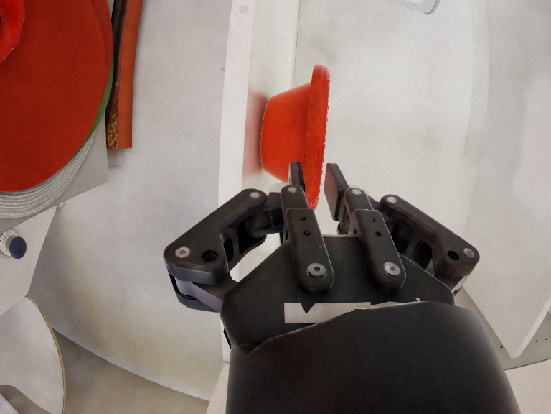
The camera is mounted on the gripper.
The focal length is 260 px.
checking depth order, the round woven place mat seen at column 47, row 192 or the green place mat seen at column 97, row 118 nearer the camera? the round woven place mat
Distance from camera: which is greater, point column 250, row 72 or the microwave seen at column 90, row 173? the microwave seen at column 90, row 173
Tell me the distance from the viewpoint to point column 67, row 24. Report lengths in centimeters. approx. 27.6 cm
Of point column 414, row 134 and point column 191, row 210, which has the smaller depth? point column 414, row 134
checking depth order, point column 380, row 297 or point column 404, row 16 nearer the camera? point column 380, row 297
